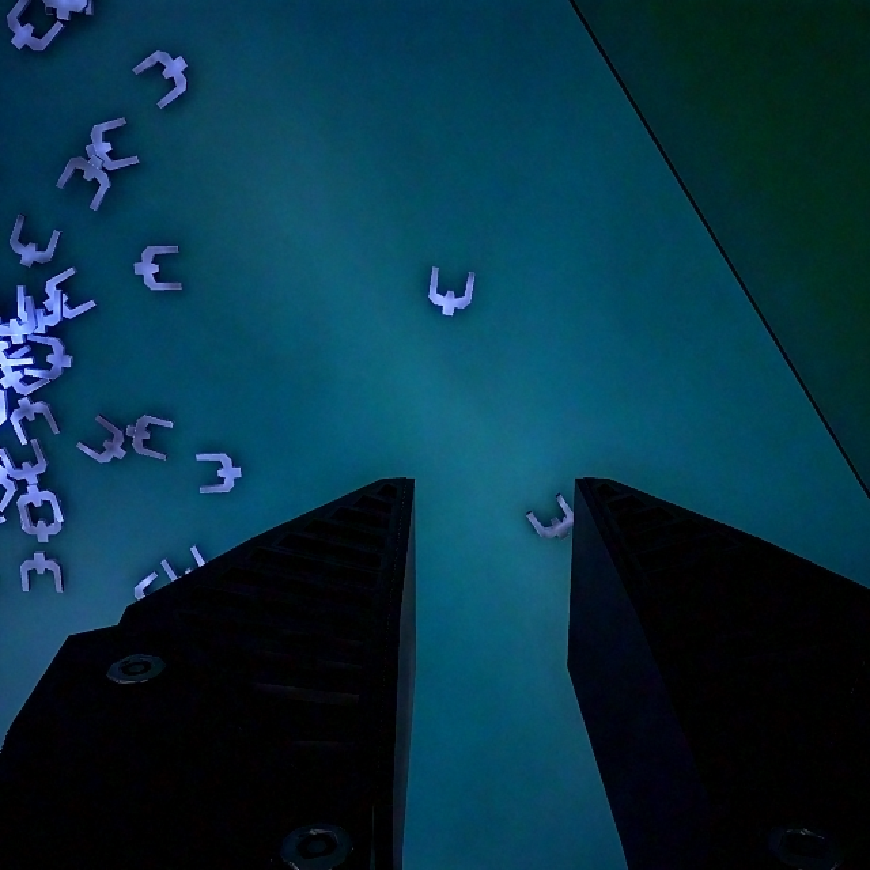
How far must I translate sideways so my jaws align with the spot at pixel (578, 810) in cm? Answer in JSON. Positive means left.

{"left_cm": -1.8}

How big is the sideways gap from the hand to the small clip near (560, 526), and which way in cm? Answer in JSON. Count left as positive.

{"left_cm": -1.3}

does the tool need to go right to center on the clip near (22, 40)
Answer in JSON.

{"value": false}

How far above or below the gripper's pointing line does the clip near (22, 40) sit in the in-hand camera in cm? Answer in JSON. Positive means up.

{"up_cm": 6.9}

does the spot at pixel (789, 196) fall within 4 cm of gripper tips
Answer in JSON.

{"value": false}

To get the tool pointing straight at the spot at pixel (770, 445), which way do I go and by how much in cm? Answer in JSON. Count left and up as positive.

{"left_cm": -4.7, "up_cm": 0.8}

